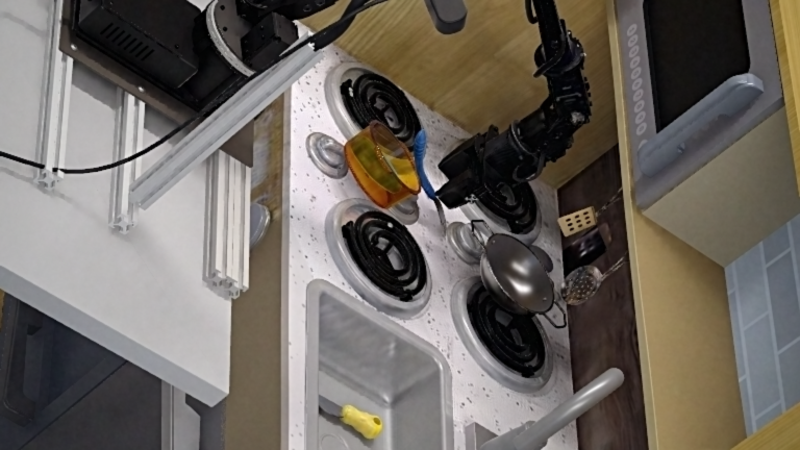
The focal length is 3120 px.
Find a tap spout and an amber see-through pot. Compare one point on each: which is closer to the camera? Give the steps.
Tap spout: pixel (563, 414), depth ≈ 284.1 cm
Amber see-through pot: pixel (377, 135), depth ≈ 315.3 cm
Compare the depths: 284.1 < 315.3
Closer: tap spout
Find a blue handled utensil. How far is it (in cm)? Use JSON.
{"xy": [419, 149], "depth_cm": 313.5}
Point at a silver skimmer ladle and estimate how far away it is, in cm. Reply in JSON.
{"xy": [577, 283], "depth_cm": 319.5}
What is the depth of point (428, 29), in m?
3.255
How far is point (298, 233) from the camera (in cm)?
302.6
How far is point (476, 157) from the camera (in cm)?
315.5
